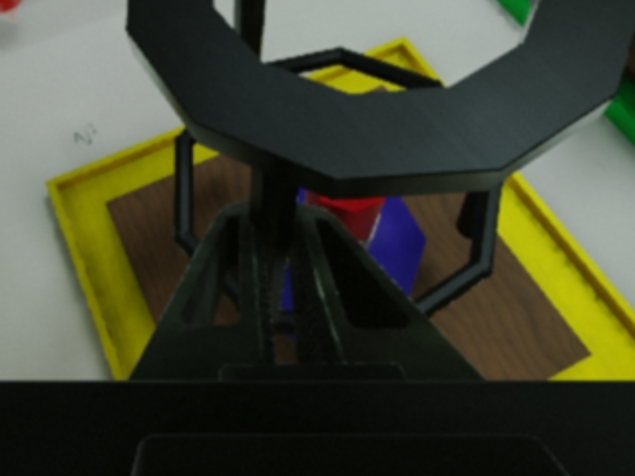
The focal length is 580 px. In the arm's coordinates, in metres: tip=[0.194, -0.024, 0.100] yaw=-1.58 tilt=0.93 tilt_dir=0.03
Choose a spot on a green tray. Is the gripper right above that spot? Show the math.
Green tray: at (632, 126)
Spot straight below the gripper: (266, 346)
Error right in the image ≈ 0.176 m
Error up in the image ≈ 0.103 m
Image right, in the arm's axes = (cos(yaw), sin(yaw)) = (cos(-1.58), sin(-1.58)) = (-0.009, -1.000)
Image up, in the arm's axes = (-sin(yaw), cos(yaw)) = (1.000, -0.009)
Move = error right × image right + error up × image up = 0.176 × (-0.009, -1.000) + 0.103 × (1.000, -0.009) = (0.101, -0.177) m
New position = tip + move = (0.194, -0.024) + (0.101, -0.177) = (0.295, -0.201) m
Distance to move = √(0.101² + (-0.177)²) = 0.204 m
Lined up (within 0.02 m)? 0.204 ≥ 0.02, so no
